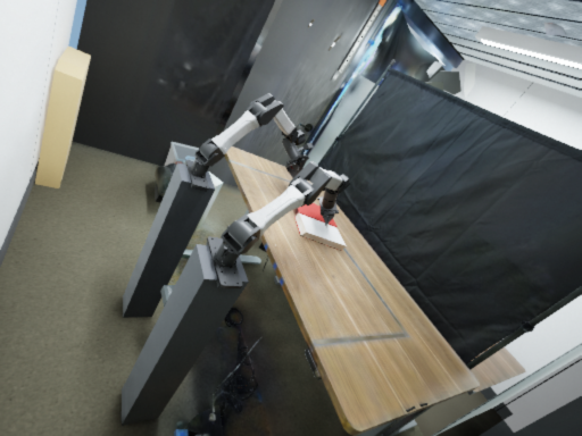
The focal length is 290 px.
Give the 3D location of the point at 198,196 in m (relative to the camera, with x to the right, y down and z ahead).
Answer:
(-0.384, -0.087, 1.223)

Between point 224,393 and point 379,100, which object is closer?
point 224,393

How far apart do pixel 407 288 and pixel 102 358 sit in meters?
1.446

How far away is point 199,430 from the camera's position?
1268mm

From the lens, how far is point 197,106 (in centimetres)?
260.9

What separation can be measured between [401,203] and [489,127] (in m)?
0.514

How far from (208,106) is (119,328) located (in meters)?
1.957

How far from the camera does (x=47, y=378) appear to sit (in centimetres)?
116.4

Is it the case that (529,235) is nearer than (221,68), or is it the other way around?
(529,235)

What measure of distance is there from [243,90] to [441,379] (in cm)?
259.2

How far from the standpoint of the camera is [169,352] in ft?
3.182

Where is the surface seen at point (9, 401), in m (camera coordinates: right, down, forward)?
(-1.011, 0.660, 1.060)

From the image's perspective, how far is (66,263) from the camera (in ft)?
5.183

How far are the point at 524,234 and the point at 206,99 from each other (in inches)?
97.21

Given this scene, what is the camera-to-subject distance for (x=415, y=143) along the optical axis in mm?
1632

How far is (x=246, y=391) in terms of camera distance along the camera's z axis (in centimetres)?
154.4

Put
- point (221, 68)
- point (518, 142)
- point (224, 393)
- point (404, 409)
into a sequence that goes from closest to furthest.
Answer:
point (404, 409) < point (518, 142) < point (224, 393) < point (221, 68)

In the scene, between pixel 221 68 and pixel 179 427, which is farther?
pixel 221 68

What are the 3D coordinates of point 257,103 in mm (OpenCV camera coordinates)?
(-139, -472, 1219)

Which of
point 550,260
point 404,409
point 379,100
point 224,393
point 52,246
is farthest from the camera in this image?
point 379,100

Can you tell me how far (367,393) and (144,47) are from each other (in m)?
2.594

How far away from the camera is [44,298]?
4.565 feet

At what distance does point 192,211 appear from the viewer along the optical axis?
1259mm
